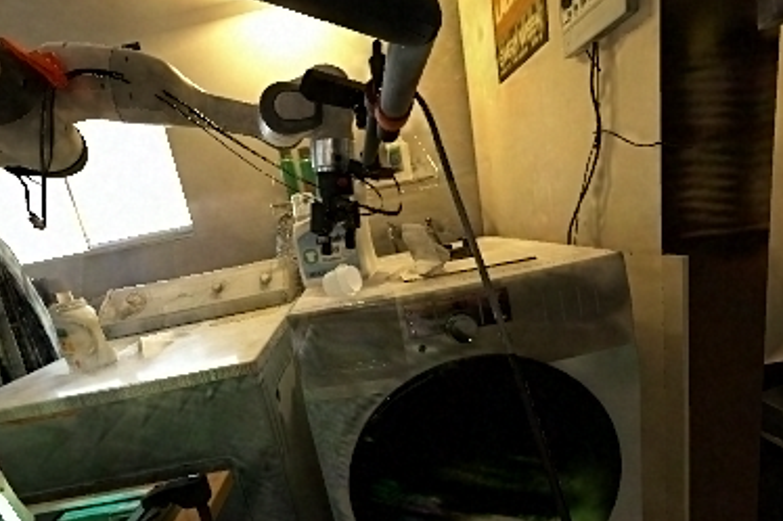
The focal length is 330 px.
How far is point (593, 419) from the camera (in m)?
0.634
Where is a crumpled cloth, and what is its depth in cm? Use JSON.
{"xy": [430, 252], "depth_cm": 74.3}
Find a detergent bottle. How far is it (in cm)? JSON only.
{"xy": [80, 348], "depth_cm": 84.4}
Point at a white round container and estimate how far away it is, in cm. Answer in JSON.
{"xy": [333, 287], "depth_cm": 69.2}
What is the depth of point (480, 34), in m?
1.252
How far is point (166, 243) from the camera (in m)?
1.540
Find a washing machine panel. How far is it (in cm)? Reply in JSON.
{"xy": [327, 333], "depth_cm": 64.9}
